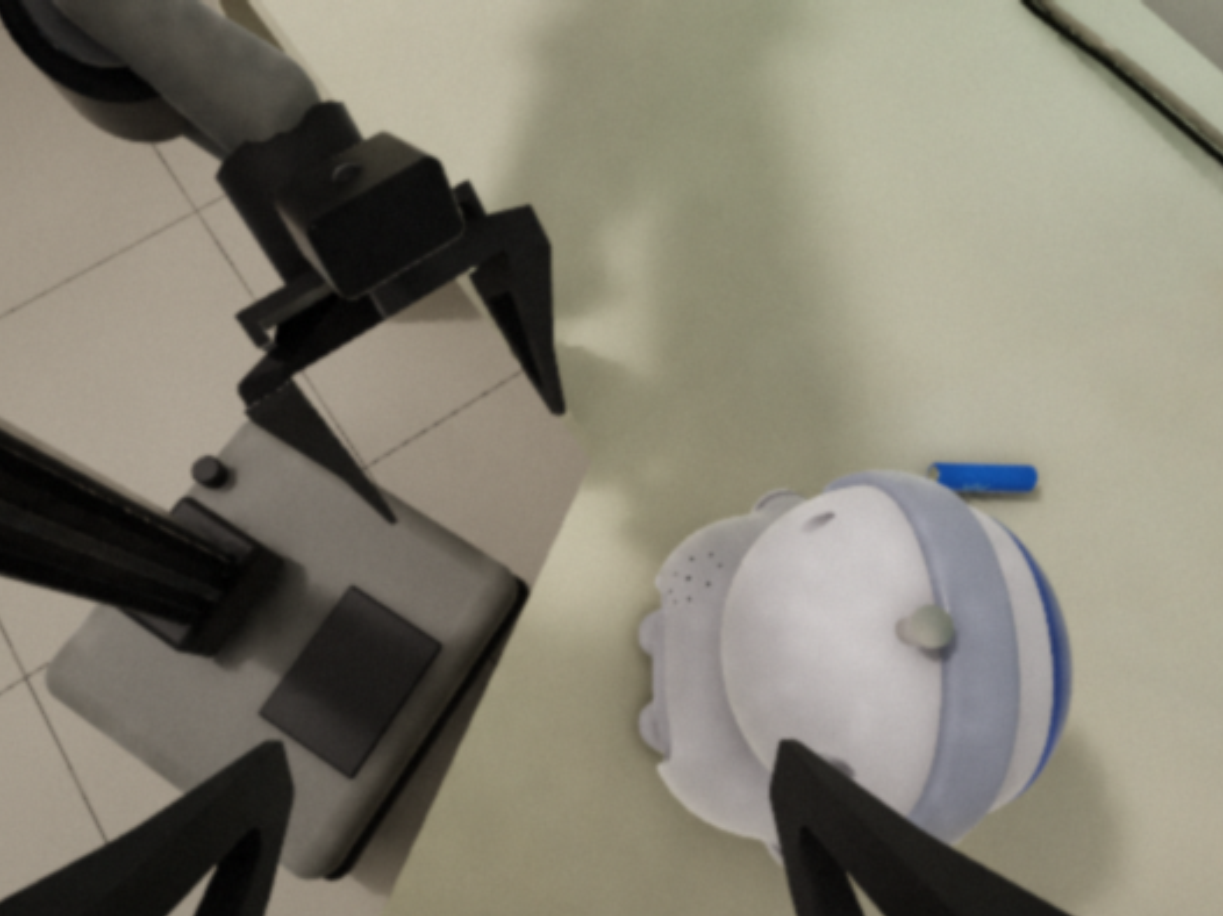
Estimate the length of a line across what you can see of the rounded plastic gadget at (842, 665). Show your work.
Physical size: about 12.2 cm
Edges: (653, 689), (1069, 638)
Apparent size = sqrt((1069 - 653)^2 + (689 - 638)^2) = 419 px
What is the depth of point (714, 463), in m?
0.362
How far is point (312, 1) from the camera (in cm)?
44.0
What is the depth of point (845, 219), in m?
0.398
